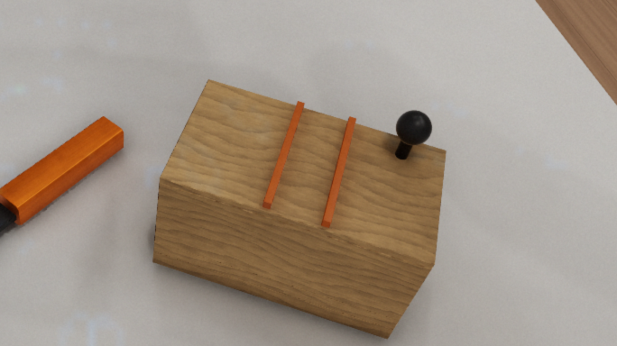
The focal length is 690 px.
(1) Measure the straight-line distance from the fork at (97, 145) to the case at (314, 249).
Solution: Best guess: 11.1 cm.
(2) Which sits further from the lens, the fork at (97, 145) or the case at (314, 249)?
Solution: The fork is the farther one.
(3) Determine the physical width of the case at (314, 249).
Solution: Maybe 9.8 cm.
